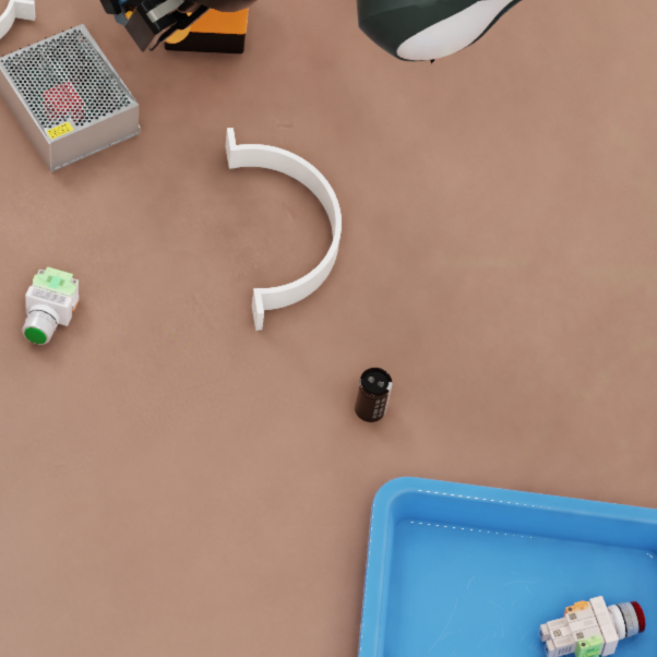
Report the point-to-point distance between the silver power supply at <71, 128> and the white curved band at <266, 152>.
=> 0.18 meters
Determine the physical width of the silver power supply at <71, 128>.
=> 0.10 meters
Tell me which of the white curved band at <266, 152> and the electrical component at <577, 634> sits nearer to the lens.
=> the electrical component
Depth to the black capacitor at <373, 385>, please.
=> 1.65 meters
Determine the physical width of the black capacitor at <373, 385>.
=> 0.03 meters
